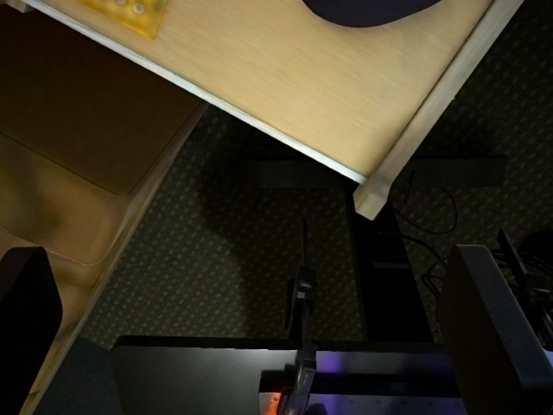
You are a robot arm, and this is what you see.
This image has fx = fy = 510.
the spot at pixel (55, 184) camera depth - 48.9 cm.
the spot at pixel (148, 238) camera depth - 133.6 cm.
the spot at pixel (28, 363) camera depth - 10.0 cm.
